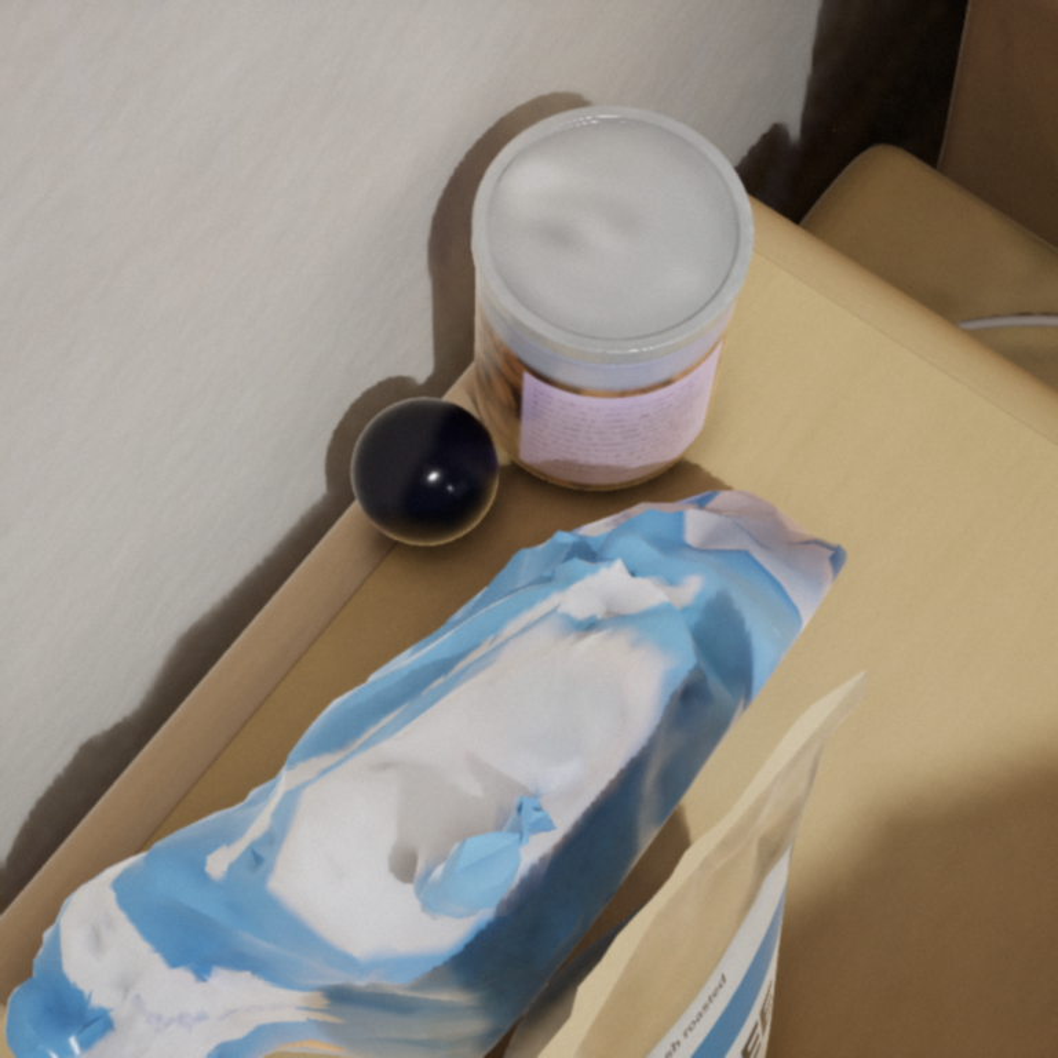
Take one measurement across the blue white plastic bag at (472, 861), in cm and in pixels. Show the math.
Physical size: about 9.6 cm
Edges: (345, 694), (557, 971)
Apparent size = sqrt((557 - 345)^2 + (971 - 694)^2) = 349 px
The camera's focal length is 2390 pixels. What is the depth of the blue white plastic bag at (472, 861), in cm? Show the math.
Distance from the camera = focal length * physical size / apparent size = 2390 * 9.6 / 349 = 65.7 cm
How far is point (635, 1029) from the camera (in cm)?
60.3
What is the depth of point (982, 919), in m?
0.78
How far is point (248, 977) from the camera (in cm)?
67.0
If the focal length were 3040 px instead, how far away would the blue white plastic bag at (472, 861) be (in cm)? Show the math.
Distance from the camera = focal length * physical size / apparent size = 3040 * 9.6 / 349 = 83.6 cm
